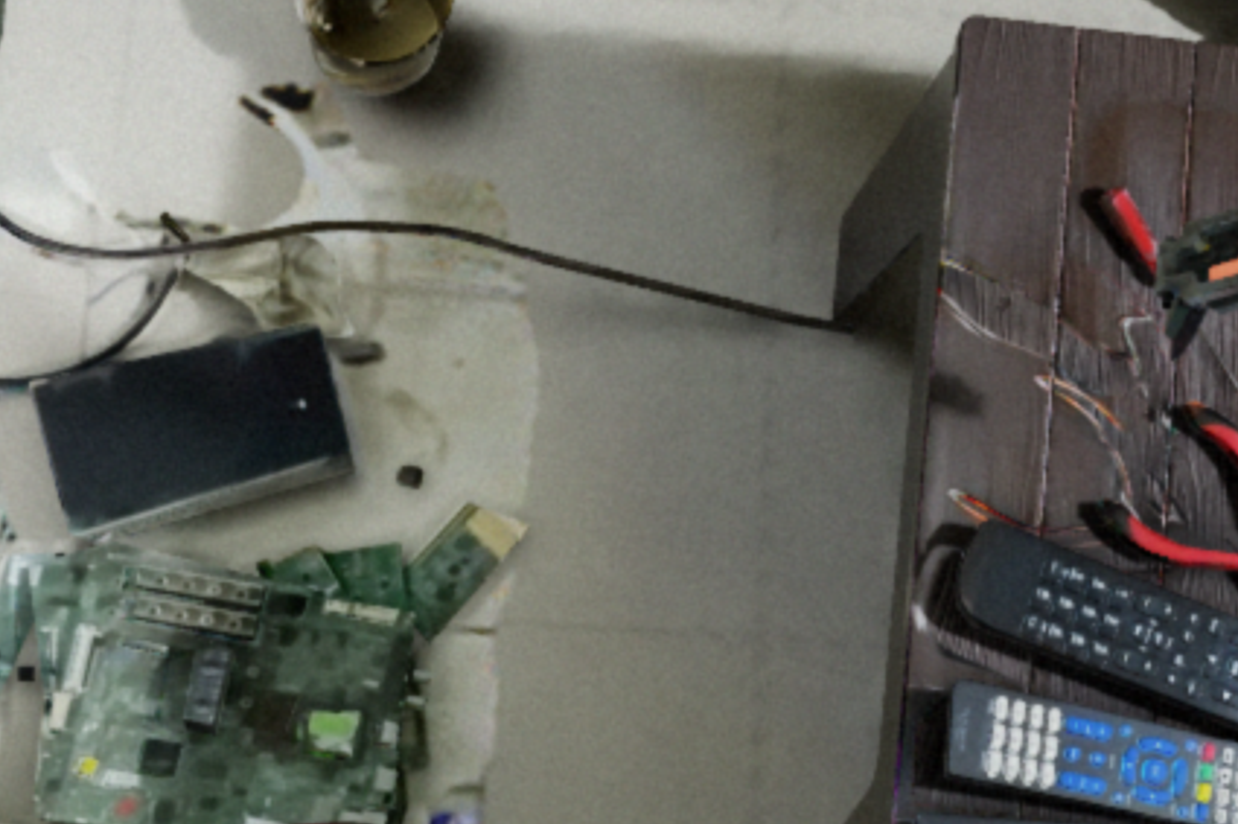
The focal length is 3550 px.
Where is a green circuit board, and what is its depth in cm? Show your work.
Pixel: (205, 679)
Endpoints: (44, 687), (407, 687)
Size in the image = 407 − 44 = 363 px
Actual size ≈ 20.1 cm
Depth = focal length × actual size ÷ size in the image = 3550 × 20.1 ÷ 363 = 196.6 cm
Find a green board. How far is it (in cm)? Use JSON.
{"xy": [467, 557], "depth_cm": 200.7}
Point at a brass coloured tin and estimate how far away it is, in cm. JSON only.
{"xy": [385, 13], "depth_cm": 210.1}
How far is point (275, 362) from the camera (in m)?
2.008
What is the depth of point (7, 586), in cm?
200.1
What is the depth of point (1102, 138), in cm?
171.0
